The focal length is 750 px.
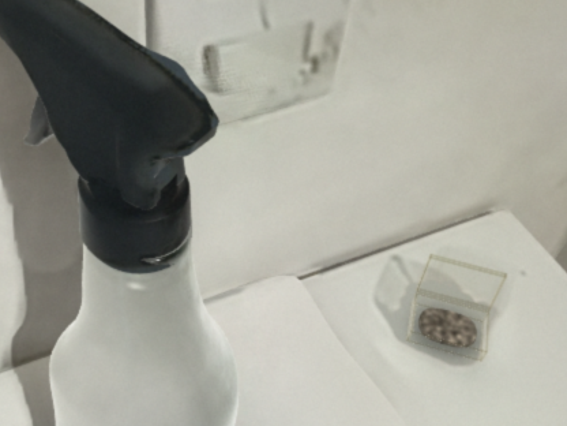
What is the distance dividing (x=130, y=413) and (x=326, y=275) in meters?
0.209

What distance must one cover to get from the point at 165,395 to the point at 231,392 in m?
0.030

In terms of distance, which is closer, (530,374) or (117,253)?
(117,253)

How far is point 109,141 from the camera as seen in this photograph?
180mm

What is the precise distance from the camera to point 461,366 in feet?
1.368

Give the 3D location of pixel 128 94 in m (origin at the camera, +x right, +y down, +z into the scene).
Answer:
(-0.037, -0.028, 0.176)

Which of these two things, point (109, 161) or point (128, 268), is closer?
point (109, 161)

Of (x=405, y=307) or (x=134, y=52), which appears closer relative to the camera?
(x=134, y=52)

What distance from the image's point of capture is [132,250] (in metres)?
0.200

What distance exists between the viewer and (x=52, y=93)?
18.8 centimetres

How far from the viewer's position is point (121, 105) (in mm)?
174

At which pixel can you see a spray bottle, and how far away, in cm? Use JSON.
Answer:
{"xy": [115, 393], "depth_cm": 25.3}

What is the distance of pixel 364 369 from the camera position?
16.04 inches

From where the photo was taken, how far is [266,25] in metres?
0.291

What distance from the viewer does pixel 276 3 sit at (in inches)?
11.24

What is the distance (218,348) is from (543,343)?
9.50 inches

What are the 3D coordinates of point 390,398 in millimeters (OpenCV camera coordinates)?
(56, 97, 398)

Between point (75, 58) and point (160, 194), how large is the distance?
0.040 metres
